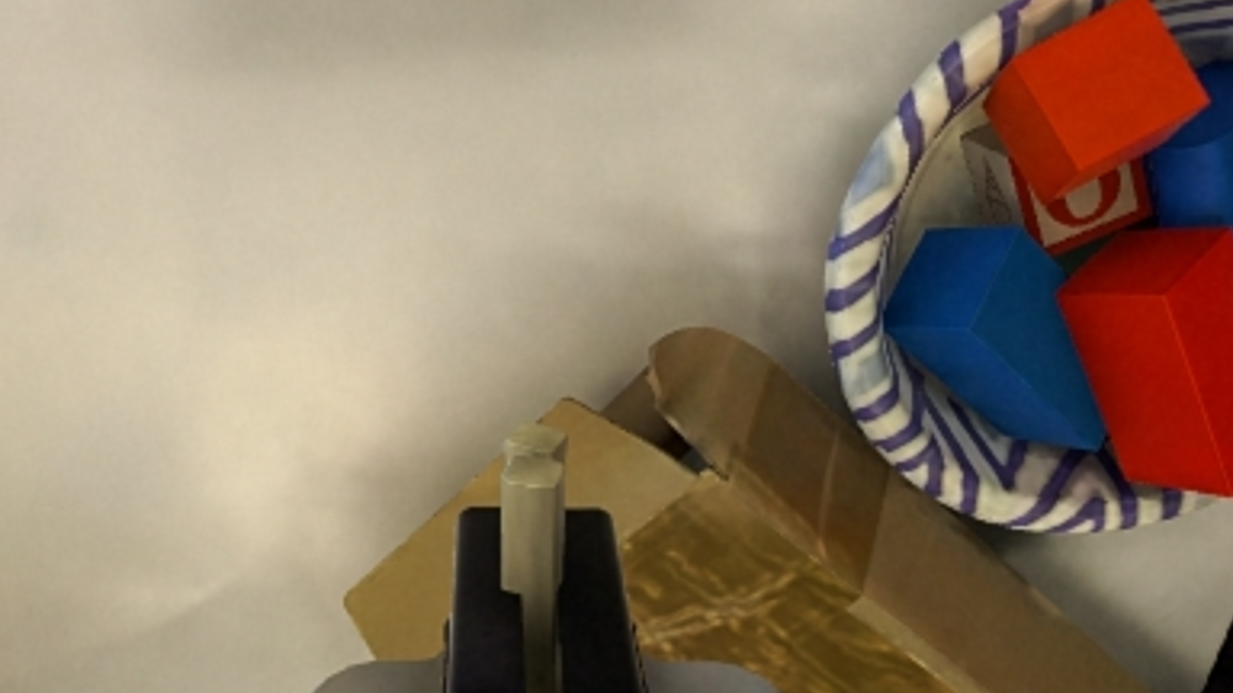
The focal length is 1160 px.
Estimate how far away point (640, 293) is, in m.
0.323
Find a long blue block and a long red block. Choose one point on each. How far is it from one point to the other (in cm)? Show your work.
Long blue block: pixel (1035, 373), depth: about 28.5 cm
Long red block: pixel (1167, 351), depth: about 26.8 cm
Gap in the image plane: about 2.3 cm
Depth gap = 28.5 - 26.8 = 1.7 cm
Straight-line distance = sqrt(gap in the image plane^2 + depth gap^2) = sqrt(2.3^2 + 1.7^2) = 2.9 cm
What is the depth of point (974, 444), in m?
0.316
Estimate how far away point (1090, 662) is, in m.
0.339
